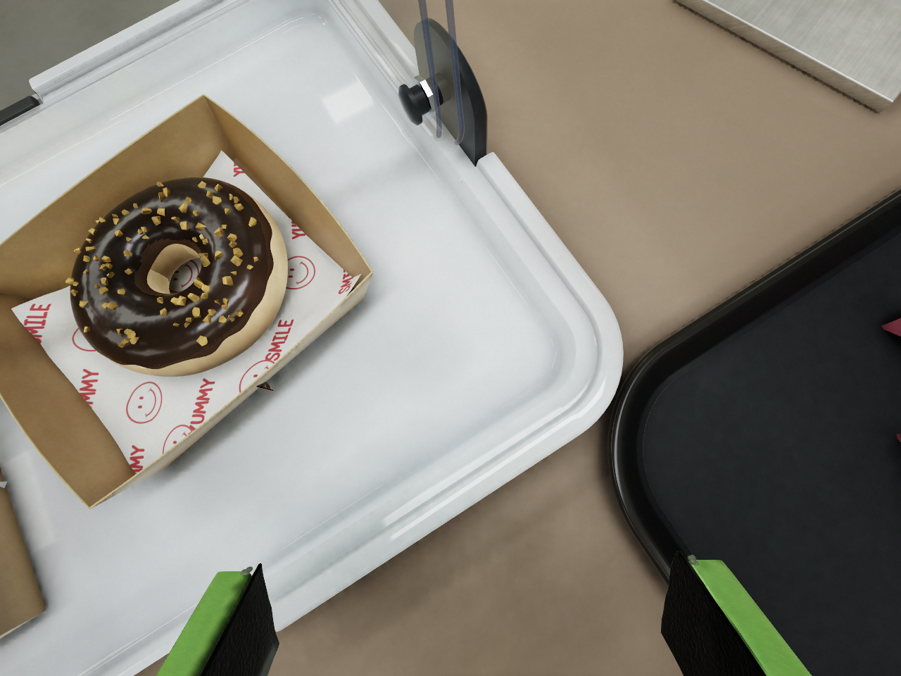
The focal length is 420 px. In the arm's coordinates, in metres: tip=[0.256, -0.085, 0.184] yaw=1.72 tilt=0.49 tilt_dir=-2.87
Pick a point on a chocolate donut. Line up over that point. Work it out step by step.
Chocolate donut: at (133, 283)
Going straight down, the gripper lands at: (472, 502)
Gap right in the picture ≈ -0.147 m
Gap up in the picture ≈ 0.093 m
Picture right, in the arm's axes = (cos(yaw), sin(yaw)) = (cos(1.72), sin(1.72)) = (-0.149, 0.989)
Picture up, in the arm's axes = (-sin(yaw), cos(yaw)) = (-0.989, -0.149)
Move = gap right × picture right + gap up × picture up = -0.147 × (-0.149, 0.989) + 0.093 × (-0.989, -0.149) = (-0.070, -0.159) m
New position = tip + move = (0.256, -0.085) + (-0.070, -0.159) = (0.186, -0.244) m
Distance to move = √((-0.070)² + (-0.159)²) = 0.174 m
Already lined up (within 0.02 m)? 0.174 ≥ 0.02, so no
